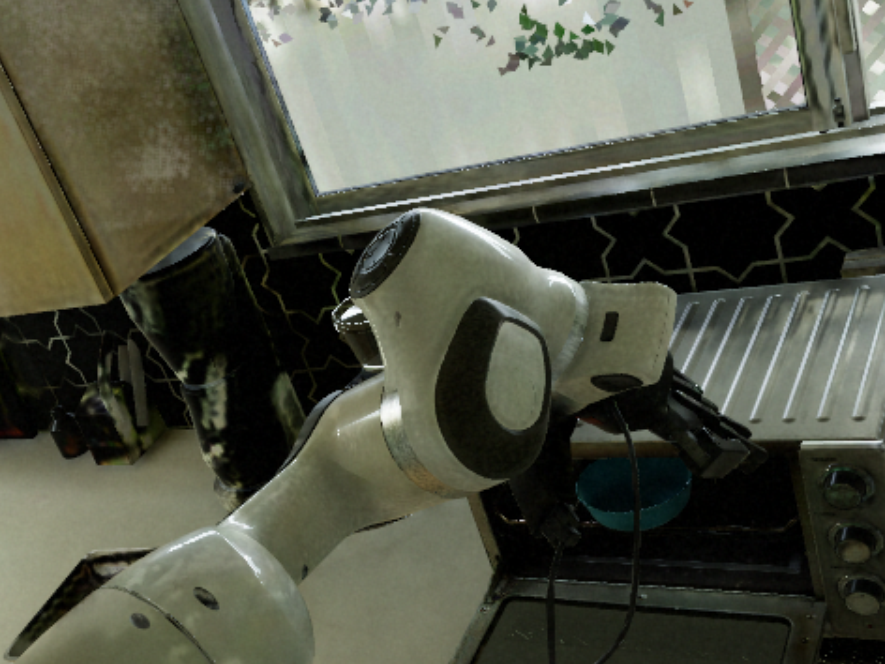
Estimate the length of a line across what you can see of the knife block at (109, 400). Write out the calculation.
Physical size ≈ 13.9 cm
Opposite edges: (75, 412), (144, 388)
Size in the image = √((144 − 75)² + (412 − 388)²) = 73 px
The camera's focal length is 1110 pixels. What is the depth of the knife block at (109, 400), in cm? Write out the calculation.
Depth = focal length × physical size ÷ size in the image = 1110 × 13.9 ÷ 73 = 211.4 cm
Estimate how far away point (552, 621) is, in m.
0.71
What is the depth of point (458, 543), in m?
1.46
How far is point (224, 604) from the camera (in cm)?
51.8
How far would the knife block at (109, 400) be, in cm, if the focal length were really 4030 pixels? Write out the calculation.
Depth = focal length × physical size ÷ size in the image = 4030 × 13.9 ÷ 73 = 767.4 cm
